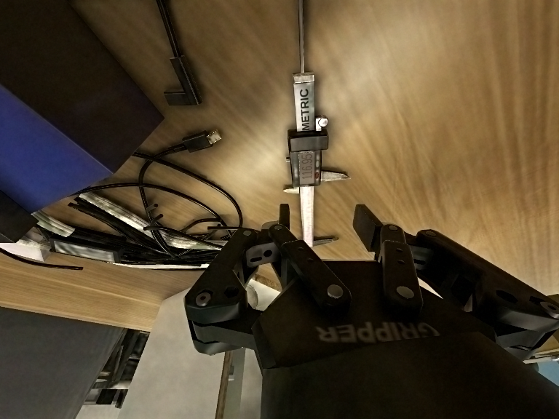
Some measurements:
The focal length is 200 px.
farther one between point (374,17) and point (496,137): point (496,137)
farther one between the silver caliper at (310,136) and point (248,415): point (248,415)
farther one between point (46,196) and point (534,222): point (534,222)
